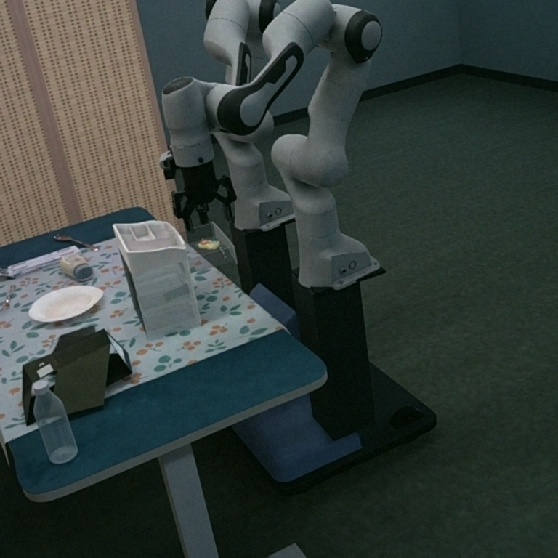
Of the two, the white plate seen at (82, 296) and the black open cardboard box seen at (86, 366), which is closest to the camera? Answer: the black open cardboard box
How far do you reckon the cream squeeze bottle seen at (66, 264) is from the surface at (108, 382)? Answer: 2.3 feet
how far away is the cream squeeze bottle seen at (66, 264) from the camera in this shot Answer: 7.8 feet
